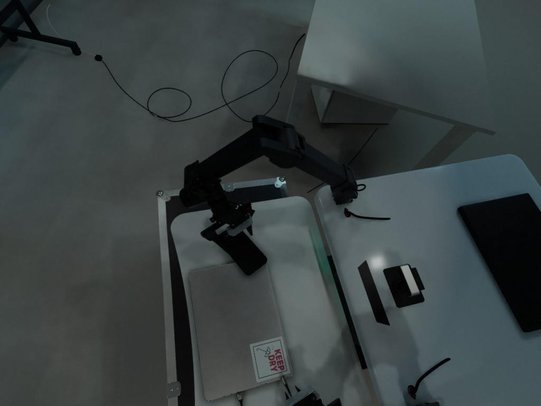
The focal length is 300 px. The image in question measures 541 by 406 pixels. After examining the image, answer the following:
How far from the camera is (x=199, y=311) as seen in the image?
81.3 cm

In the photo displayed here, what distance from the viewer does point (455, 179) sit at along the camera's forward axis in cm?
101.8

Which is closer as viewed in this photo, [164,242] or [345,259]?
[345,259]

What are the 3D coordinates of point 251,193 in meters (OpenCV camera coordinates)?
(-0.077, -0.038, 1.220)

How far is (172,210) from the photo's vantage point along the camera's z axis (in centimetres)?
115.0

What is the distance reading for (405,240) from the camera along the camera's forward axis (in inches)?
35.75

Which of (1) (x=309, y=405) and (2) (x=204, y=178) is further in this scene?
(2) (x=204, y=178)

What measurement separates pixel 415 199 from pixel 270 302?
1.880ft

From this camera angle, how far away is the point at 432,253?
2.937ft

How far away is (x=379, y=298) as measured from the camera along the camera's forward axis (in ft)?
2.711

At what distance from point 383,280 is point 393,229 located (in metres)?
0.168

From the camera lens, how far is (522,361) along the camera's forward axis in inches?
30.76

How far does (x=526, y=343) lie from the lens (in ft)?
2.629

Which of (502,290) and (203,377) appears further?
(502,290)

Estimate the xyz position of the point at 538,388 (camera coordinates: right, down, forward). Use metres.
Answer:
(0.681, 0.471, 0.756)

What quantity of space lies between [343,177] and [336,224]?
0.585 feet

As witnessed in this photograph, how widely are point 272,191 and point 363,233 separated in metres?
0.451

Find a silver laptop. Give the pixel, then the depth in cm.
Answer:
(247, 309), 82.9 cm
